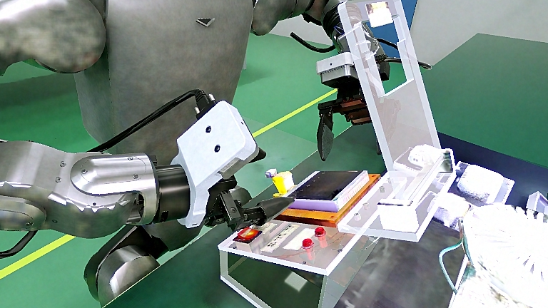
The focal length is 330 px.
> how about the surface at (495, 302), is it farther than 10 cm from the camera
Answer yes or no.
yes
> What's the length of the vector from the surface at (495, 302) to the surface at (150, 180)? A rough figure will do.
about 32 cm
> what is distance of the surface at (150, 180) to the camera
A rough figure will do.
about 25 cm
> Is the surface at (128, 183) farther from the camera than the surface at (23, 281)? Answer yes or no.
no
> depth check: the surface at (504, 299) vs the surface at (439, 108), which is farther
the surface at (439, 108)
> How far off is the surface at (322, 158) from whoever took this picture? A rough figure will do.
about 45 cm
